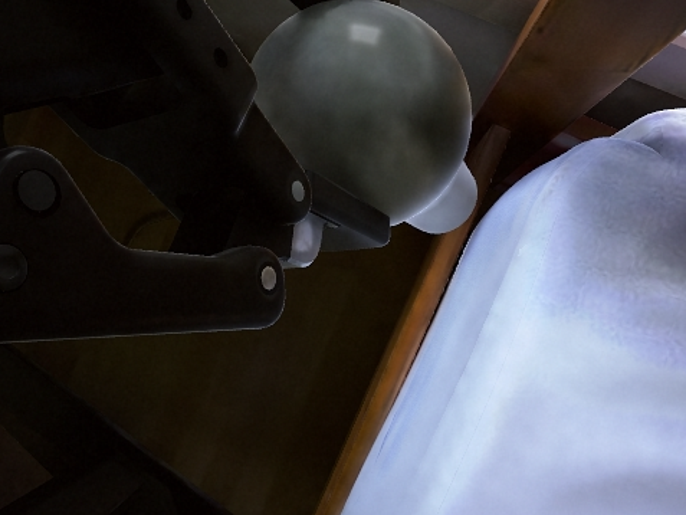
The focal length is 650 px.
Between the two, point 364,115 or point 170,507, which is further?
point 170,507

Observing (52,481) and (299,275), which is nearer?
(52,481)

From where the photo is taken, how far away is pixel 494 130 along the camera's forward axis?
617 mm

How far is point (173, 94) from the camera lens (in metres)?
0.109

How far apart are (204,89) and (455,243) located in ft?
1.733

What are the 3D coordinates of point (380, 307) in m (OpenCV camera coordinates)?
(0.065, 0.087, 1.139)

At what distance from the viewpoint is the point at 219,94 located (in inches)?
3.96

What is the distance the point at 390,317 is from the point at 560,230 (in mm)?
759

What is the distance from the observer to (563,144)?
624 millimetres

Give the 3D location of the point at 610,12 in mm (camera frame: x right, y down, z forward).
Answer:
(152, -139, 368)

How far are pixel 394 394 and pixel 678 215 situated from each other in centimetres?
31.4

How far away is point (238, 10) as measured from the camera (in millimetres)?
932

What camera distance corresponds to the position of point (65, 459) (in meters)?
1.050

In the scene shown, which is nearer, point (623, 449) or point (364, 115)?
point (364, 115)

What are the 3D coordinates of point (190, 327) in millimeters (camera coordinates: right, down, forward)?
(-23, 10, 98)

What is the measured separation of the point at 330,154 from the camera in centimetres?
14.6

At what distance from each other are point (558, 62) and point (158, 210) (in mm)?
855

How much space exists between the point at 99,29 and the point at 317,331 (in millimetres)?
1061

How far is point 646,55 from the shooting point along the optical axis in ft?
1.296

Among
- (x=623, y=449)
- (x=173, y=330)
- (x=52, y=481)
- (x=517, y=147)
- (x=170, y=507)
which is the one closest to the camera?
(x=173, y=330)

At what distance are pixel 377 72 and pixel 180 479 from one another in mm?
1031

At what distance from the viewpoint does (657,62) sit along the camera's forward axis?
22.91 inches

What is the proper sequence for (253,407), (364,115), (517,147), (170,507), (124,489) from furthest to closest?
(253,407) > (170,507) > (124,489) > (517,147) > (364,115)
